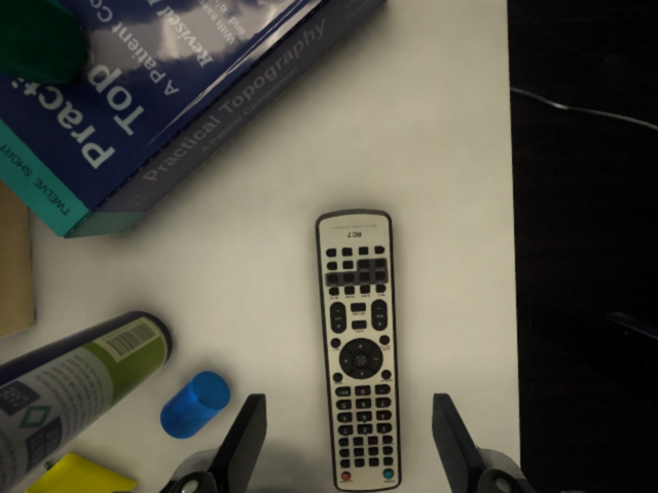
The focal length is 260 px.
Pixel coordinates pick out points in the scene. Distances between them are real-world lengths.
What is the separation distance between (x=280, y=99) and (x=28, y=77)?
0.387 feet

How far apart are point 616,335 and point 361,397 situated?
16.59 inches

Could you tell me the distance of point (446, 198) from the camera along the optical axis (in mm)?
181

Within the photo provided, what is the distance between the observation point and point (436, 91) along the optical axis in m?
0.173

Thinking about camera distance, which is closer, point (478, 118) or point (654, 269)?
point (478, 118)

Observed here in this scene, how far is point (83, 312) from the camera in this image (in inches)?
8.43

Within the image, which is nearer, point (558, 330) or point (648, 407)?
point (558, 330)

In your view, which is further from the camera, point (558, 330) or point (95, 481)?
point (558, 330)

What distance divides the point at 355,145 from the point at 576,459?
5.186 ft

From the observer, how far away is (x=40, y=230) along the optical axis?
0.208 m

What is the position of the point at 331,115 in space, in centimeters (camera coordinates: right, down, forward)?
(0.3, -9.0, 18.1)

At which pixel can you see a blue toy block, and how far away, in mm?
[186, 403], 185 mm

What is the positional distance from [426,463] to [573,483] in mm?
1455

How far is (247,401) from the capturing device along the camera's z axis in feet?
0.383

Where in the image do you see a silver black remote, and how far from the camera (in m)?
(356, 450), 0.186 m

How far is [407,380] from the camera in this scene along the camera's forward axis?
201 millimetres

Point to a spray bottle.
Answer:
[77,371]

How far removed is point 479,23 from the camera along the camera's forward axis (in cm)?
16.5

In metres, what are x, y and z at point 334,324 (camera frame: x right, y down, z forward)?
(0.005, 0.052, 0.175)

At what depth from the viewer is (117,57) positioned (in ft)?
0.466
